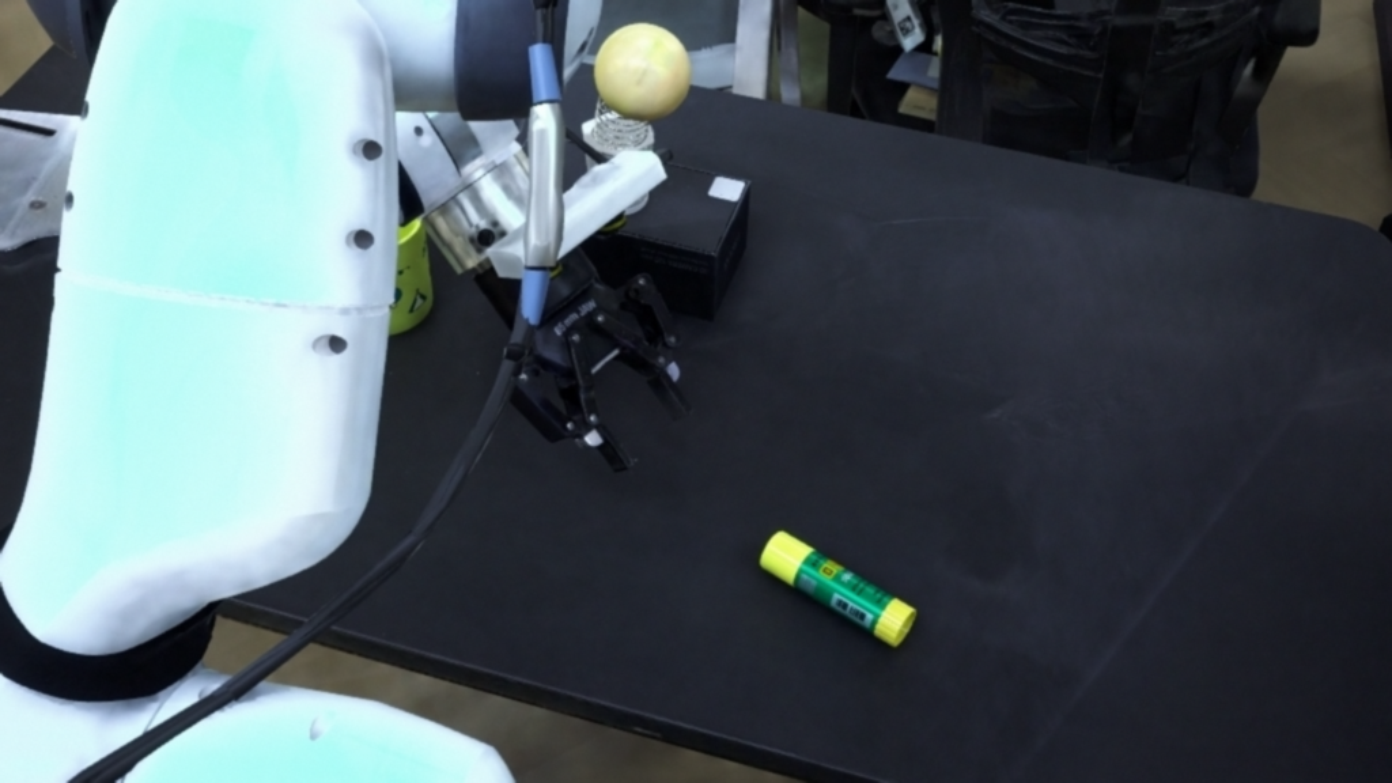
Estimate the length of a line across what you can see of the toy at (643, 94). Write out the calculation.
True span ≈ 6.4 cm
Opposite edges: (596, 85), (680, 102)
Apparent span = √((680 - 596)² + (102 - 85)²) = 86 px
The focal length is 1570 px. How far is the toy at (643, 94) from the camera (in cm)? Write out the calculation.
Distance = focal length · true span / apparent span = 1570 · 6.4 / 86 = 116.8 cm
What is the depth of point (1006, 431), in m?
1.244
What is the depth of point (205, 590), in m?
0.514
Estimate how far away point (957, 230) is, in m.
1.407
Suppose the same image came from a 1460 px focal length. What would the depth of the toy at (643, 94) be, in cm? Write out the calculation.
Distance = focal length · true span / apparent span = 1460 · 6.4 / 86 = 108.7 cm
